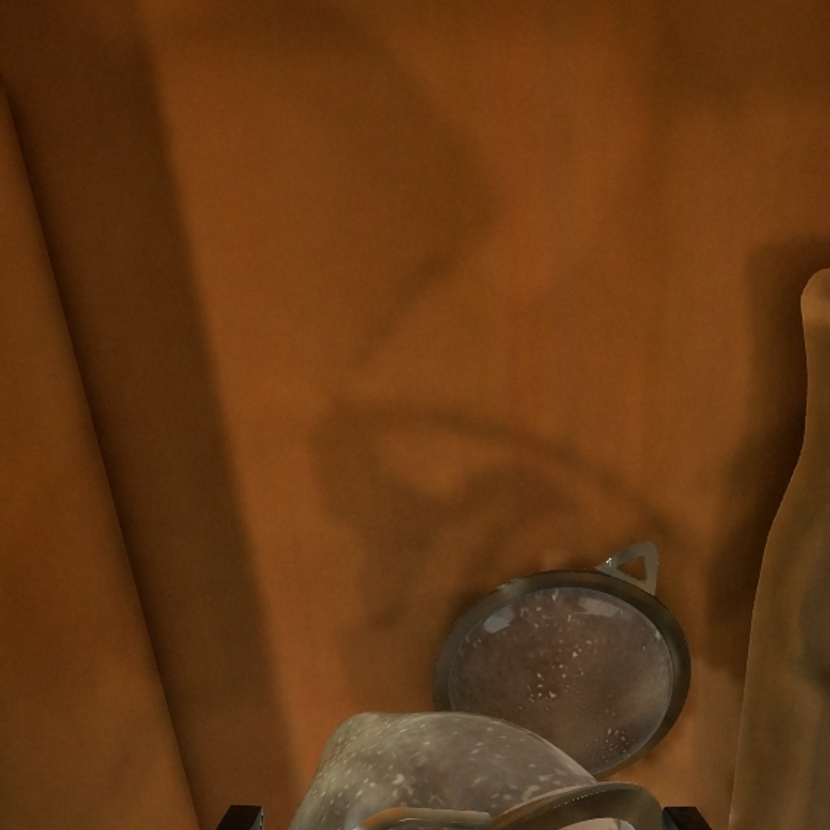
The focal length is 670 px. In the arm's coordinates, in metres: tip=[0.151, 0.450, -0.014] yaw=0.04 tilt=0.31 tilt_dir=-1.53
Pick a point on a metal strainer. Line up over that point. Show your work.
Metal strainer: pixel (613, 691)
Spot straight below the gripper: (463, 729)
Error right in the picture ≈ 0.041 m
Error up in the picture ≈ 0.012 m
Picture right, in the arm's axes = (cos(yaw), sin(yaw)) = (cos(0.04), sin(0.04)) = (0.999, 0.040)
Picture up, in the arm's axes = (-sin(yaw), cos(yaw)) = (-0.040, 0.999)
Move = error right × picture right + error up × picture up = 0.041 × (0.999, 0.040) + 0.012 × (-0.040, 0.999) = (0.040, 0.014) m
Goal = tip + move = (0.151, 0.450) + (0.040, 0.014) = (0.191, 0.464) m
Length of the move = √(0.040² + 0.014²) = 0.042 m
Lined up before moving (within 0.02 m)? 0.042 ≥ 0.02, so no
